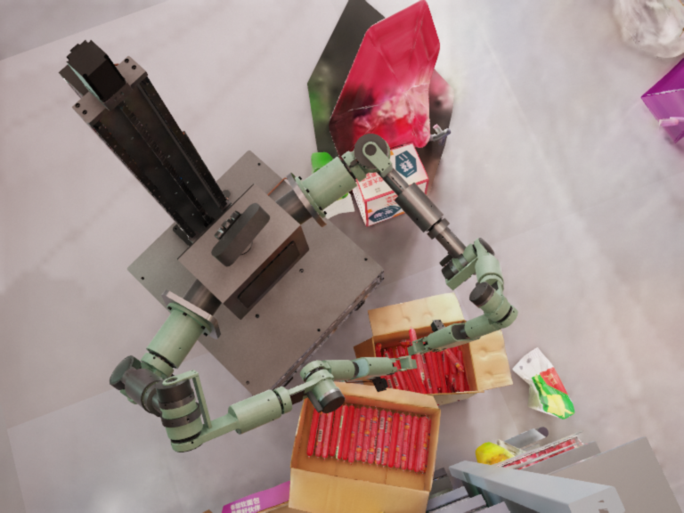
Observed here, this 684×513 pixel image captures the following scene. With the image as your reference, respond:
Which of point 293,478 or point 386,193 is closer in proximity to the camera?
point 293,478

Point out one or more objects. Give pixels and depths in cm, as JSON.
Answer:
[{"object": "brown cardboard box", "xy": [411, 490], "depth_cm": 175.0}]

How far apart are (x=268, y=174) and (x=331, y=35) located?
2.685ft

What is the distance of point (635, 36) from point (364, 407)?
178.5 cm

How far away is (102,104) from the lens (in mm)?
1267

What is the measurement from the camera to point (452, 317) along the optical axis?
216.1cm

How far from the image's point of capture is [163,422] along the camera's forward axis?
136.2 cm

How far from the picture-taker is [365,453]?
185.9 cm

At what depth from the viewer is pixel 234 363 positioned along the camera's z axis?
2058 millimetres

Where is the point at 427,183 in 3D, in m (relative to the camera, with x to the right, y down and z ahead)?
(0.275, -0.237, 2.290)

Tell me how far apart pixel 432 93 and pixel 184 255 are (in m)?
1.300

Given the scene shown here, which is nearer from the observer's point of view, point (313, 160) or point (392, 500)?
point (392, 500)

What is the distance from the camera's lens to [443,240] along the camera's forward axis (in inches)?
74.46

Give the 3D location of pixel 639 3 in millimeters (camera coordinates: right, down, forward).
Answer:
(1124, -956, 2678)

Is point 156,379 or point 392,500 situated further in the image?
point 392,500

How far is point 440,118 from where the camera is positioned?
261.8 cm

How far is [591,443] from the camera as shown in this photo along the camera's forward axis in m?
1.530

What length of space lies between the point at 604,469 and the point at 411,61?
5.253 ft
